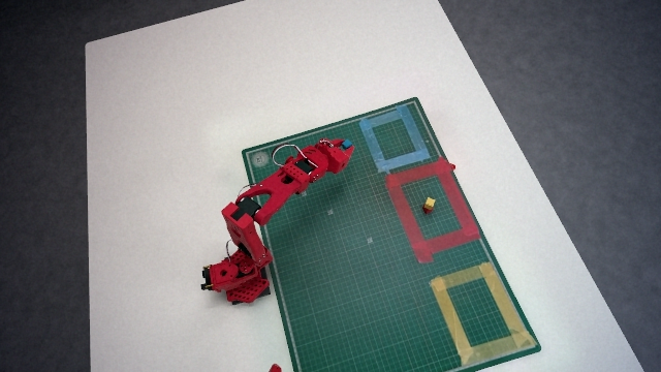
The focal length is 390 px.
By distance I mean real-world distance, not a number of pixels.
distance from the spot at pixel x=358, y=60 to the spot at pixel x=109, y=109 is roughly six hundred sixty-eight millimetres
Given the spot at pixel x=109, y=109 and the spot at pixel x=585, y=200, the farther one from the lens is the spot at pixel x=585, y=200.
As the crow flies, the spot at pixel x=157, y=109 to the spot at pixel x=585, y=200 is one thousand six hundred thirteen millimetres.
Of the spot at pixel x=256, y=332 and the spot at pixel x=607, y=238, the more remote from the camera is the spot at pixel x=607, y=238.
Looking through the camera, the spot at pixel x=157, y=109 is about one thousand twenty-one millimetres away.
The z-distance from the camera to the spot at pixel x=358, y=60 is one thousand thirty-one millimetres.
